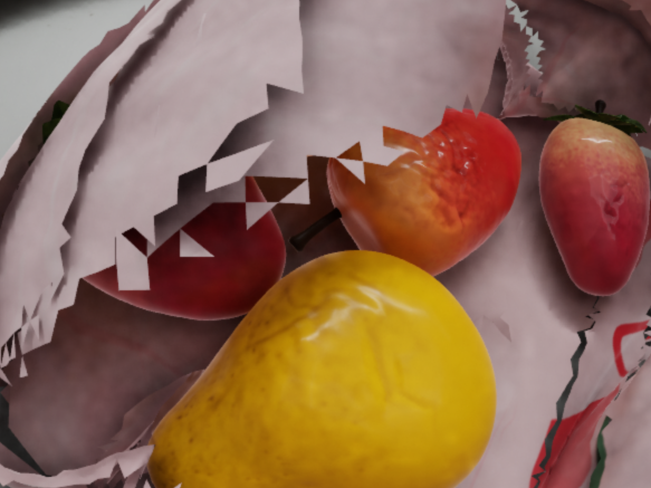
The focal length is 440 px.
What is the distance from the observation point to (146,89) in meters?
0.07

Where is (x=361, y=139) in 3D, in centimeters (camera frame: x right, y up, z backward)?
(0.6, 1.8, -7.2)

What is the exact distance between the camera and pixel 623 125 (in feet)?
0.50

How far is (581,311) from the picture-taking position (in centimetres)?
15.7

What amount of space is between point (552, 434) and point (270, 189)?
13.7 centimetres

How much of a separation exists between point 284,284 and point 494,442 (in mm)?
89

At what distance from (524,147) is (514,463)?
0.14 m

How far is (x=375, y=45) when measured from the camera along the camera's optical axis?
0.07m

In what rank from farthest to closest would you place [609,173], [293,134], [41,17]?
[41,17]
[609,173]
[293,134]

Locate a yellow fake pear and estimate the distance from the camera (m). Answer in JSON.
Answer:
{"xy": [400, 354], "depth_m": 0.083}

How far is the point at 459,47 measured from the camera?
0.251 feet

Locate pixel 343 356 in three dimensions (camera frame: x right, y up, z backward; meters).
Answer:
(0.003, -0.021, -0.080)

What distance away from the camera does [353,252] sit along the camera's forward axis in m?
0.10

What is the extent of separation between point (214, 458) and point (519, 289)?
12.1 centimetres

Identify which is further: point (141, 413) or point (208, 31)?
point (141, 413)

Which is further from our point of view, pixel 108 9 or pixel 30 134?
pixel 108 9

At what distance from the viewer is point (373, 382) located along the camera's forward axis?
8.0 centimetres

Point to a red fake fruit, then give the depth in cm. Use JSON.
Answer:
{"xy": [595, 160], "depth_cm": 13.7}

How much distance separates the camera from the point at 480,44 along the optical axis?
7.6cm
